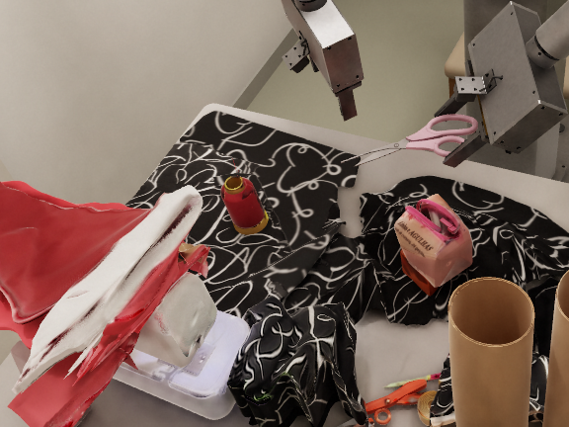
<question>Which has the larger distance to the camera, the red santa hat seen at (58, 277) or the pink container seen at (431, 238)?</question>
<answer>The pink container</answer>
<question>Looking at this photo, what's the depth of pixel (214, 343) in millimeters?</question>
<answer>1065 mm</answer>
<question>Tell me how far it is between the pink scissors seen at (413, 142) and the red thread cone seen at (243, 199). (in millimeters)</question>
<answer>314 mm</answer>
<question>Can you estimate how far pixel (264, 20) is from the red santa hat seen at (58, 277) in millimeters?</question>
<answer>1995 mm</answer>
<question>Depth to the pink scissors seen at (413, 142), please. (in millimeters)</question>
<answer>1044 mm</answer>
